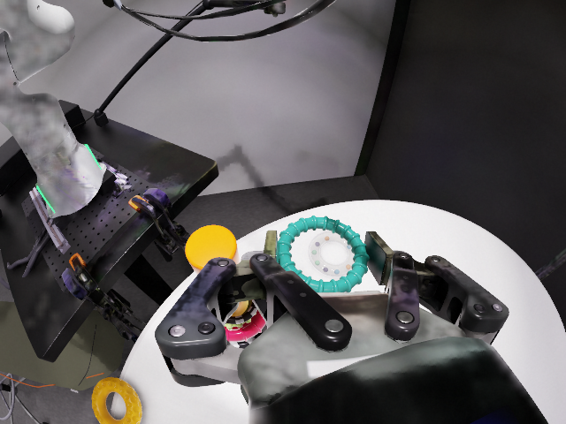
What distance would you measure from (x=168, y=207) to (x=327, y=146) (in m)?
1.560

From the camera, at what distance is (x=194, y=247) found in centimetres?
17.4

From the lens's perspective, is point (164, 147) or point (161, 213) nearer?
point (161, 213)

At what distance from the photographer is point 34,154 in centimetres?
26.8

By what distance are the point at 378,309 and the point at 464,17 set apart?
1.429 meters

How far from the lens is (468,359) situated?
0.100 feet

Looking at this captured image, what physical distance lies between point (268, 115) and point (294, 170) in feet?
1.789

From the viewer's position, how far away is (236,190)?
1.969 meters

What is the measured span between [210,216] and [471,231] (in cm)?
166.4

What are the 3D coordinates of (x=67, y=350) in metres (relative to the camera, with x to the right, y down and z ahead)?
(-1.006, 0.647, 0.700)

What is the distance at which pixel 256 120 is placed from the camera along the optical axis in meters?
1.524

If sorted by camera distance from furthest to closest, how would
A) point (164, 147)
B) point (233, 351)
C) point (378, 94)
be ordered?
1. point (378, 94)
2. point (164, 147)
3. point (233, 351)

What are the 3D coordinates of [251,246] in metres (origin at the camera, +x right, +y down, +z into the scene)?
(-0.052, 0.056, 0.399)

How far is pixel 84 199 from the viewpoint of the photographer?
387 millimetres

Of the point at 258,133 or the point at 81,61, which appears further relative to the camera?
the point at 258,133

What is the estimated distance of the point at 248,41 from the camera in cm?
110.9

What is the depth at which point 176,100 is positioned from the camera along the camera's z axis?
1.277 m
